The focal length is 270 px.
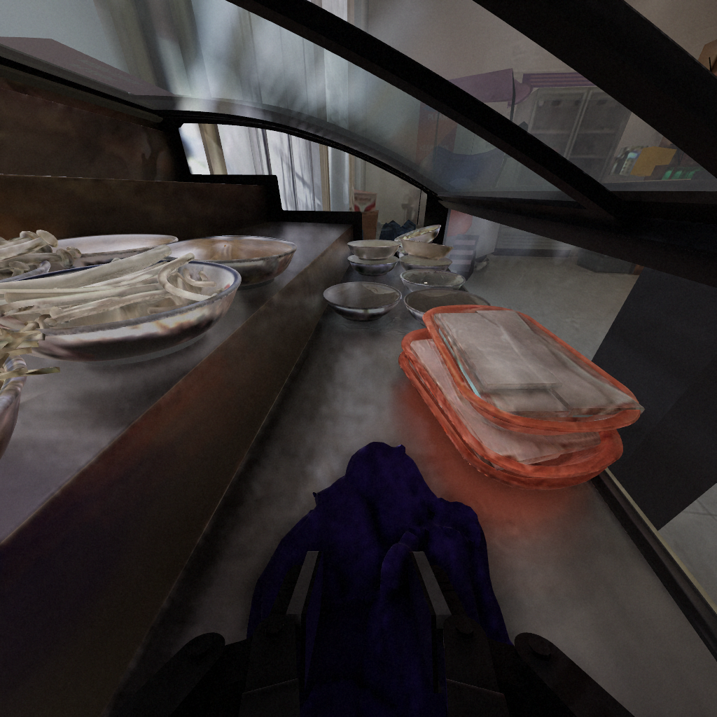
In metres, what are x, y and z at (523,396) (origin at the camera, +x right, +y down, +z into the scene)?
(0.117, 0.027, 0.188)

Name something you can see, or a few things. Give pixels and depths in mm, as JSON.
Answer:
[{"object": "food display counter", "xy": [446, 134], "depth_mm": 221}, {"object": "loose white mushrooms", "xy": [11, 253], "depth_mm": 176}]

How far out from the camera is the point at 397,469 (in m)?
0.174

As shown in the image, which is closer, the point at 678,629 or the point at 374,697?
the point at 374,697

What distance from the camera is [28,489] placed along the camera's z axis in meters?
0.094

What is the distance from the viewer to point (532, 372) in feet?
0.663

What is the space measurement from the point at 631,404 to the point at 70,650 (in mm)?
311

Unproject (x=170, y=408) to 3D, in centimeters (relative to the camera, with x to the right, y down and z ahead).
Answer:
(-10.1, 2.7, 14.3)

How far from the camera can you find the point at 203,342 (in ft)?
0.611

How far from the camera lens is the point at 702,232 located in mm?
140

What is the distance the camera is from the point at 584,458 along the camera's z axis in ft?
0.614

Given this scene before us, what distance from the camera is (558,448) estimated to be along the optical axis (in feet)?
0.615

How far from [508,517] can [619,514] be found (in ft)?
0.253

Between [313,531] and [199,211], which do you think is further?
[199,211]

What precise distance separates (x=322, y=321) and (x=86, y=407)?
34.6 centimetres

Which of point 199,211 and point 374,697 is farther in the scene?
point 199,211

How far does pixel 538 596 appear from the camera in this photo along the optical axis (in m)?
0.148

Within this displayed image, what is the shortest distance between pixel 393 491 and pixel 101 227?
0.484m
